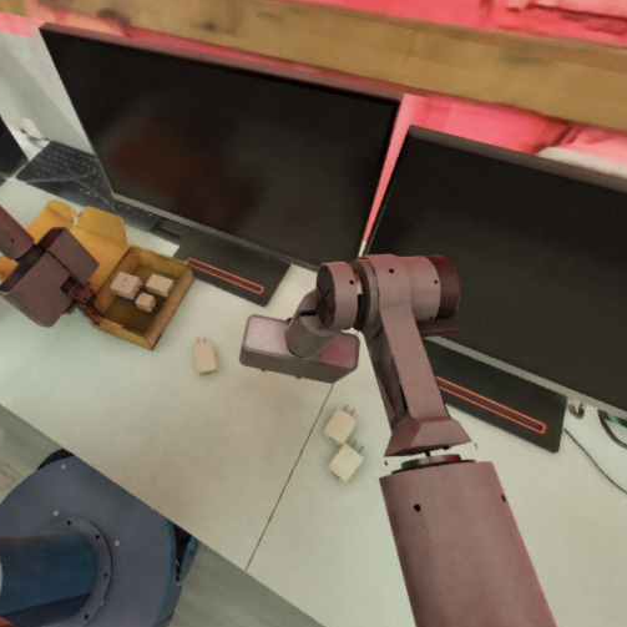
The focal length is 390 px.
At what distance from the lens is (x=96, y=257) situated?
0.678 metres

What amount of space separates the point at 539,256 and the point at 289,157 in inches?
11.72

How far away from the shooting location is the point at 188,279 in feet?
2.356

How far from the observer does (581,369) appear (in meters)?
0.552

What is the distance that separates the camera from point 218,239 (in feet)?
2.612

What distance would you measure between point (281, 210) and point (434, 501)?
0.449 meters

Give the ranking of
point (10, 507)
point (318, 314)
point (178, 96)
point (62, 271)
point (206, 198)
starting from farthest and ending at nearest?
point (10, 507) → point (206, 198) → point (62, 271) → point (178, 96) → point (318, 314)

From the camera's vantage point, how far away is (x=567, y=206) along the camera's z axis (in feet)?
1.311

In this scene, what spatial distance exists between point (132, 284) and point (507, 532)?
648mm

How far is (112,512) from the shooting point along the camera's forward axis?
915 mm

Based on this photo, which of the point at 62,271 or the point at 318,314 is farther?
the point at 62,271

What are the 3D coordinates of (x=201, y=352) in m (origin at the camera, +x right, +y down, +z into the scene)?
(-0.209, 0.064, 0.649)

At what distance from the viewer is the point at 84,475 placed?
94.6 cm

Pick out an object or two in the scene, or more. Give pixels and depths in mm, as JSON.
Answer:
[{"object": "black monitor", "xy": [262, 127], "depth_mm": 481}]

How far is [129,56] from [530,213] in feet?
1.636

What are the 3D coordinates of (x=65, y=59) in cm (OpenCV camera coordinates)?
(-36.4, -37.0, 49.6)

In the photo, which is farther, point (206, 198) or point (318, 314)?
point (206, 198)

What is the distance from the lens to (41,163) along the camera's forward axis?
841 millimetres
